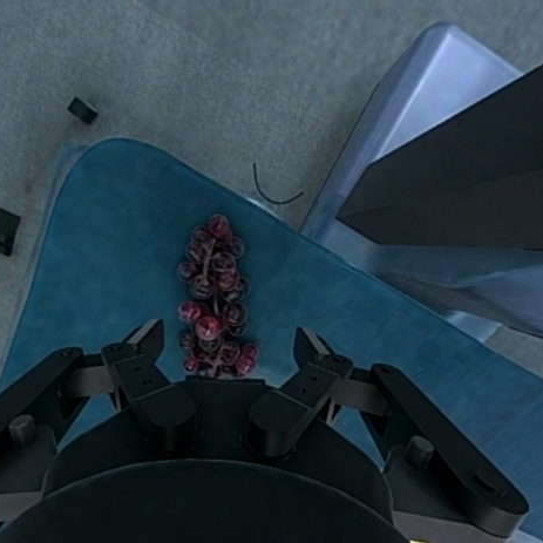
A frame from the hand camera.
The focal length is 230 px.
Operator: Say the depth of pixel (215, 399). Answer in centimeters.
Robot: I'd say 6.8 centimeters.
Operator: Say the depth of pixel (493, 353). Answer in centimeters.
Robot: I'd say 27.0 centimeters.
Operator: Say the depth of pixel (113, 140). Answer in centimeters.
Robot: I'd say 18.7 centimeters.
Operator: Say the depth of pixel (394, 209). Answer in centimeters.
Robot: I'd say 46.2 centimeters.
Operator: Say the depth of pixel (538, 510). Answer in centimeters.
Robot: I'd say 31.4 centimeters.
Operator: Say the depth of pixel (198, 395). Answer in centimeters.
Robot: I'd say 6.8 centimeters.
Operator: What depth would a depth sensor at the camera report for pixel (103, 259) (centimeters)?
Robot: Somewhere near 19.2 centimeters.
